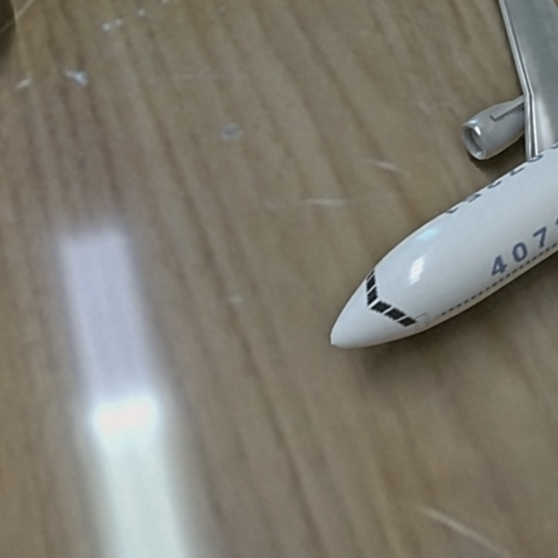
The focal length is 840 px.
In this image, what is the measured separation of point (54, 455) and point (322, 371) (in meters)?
0.051

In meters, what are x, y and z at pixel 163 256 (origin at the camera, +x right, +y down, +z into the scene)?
(-0.023, -0.005, 0.171)

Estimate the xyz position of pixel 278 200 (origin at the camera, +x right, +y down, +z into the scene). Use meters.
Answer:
(0.000, -0.016, 0.174)

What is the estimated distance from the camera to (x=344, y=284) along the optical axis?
0.165 metres

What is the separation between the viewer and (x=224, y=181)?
17.7cm

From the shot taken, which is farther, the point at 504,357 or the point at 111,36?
the point at 111,36

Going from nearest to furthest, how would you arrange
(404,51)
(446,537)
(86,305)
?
(446,537) → (86,305) → (404,51)

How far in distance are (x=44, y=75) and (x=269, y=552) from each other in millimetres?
118

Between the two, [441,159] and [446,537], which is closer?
[446,537]

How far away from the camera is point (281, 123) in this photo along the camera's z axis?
0.183 m

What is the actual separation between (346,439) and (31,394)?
60 mm

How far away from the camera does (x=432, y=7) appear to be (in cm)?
19.4

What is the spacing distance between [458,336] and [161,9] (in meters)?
0.107

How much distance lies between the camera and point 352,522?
0.476ft

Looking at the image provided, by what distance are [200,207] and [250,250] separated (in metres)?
0.015

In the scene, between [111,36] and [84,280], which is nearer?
[84,280]

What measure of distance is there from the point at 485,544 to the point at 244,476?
0.141 ft

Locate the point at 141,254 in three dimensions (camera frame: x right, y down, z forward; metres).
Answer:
(-0.028, -0.005, 0.171)

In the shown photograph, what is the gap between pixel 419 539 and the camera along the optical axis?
0.143m

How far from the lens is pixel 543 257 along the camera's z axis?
147 millimetres

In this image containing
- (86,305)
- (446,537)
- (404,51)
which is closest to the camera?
(446,537)

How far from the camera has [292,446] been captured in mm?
152

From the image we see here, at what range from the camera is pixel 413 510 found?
0.145 metres
